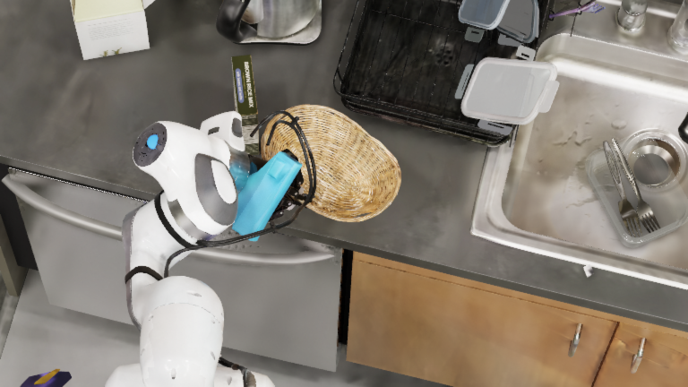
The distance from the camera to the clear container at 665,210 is 4.0 m.
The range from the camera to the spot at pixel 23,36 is 4.0 m.
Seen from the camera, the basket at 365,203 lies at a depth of 3.7 m.
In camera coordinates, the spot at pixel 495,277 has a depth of 3.8 m.
